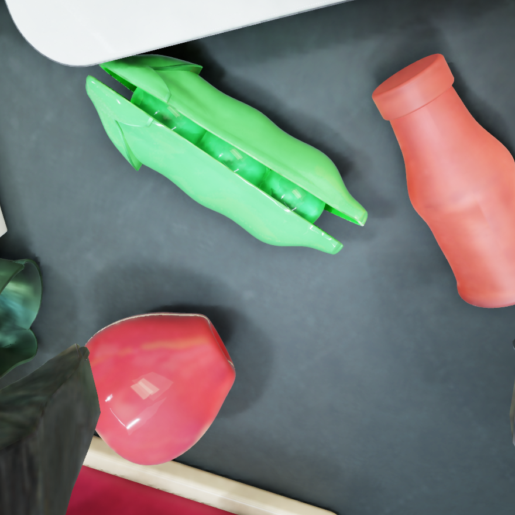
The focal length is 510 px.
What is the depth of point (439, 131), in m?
0.139
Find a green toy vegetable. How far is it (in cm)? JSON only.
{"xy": [245, 204], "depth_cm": 15.3}
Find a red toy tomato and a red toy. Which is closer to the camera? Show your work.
Red toy tomato: pixel (175, 404), depth: about 16.7 cm
Red toy: pixel (480, 176), depth: about 13.9 cm
Comparison: 13.9 < 16.7
Closer: red toy
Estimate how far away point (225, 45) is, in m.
0.159
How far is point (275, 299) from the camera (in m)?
0.198
